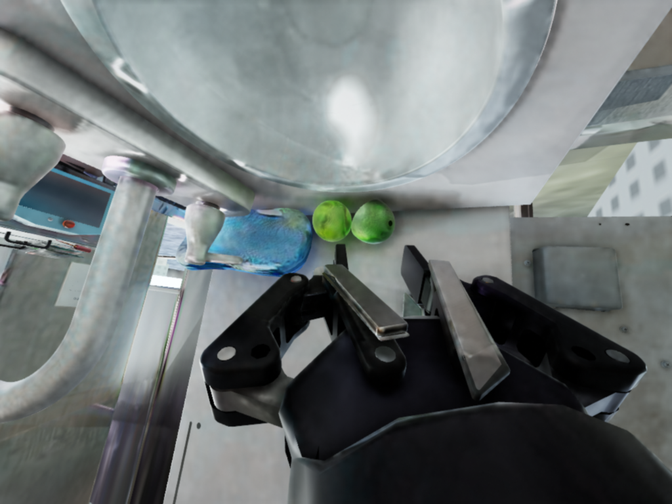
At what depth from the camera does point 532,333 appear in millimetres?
107

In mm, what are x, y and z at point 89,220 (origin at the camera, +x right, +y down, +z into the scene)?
(-1062, -137, 1094)

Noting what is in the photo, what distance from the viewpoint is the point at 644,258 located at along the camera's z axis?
35.3 cm

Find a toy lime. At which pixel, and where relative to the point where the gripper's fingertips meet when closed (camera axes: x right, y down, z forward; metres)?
(338, 225), offset (-0.023, -0.023, 0.023)

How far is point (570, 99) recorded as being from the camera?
0.095 meters

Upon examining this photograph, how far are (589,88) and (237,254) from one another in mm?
224

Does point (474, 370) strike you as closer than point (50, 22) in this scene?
Yes

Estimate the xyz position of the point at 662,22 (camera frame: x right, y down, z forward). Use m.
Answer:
(0.224, -0.157, 0.174)

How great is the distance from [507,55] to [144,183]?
18.7 cm

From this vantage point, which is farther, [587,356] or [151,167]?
[151,167]

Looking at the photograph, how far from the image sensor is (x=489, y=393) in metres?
0.069

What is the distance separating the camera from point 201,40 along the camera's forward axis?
0.126 metres

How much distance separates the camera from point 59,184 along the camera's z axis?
100.8cm

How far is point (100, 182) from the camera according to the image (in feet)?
3.943

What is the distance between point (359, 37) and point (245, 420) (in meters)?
0.188

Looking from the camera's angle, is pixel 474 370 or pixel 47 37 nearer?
pixel 474 370

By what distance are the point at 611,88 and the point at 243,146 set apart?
0.174 metres

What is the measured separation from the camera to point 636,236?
36.1 cm
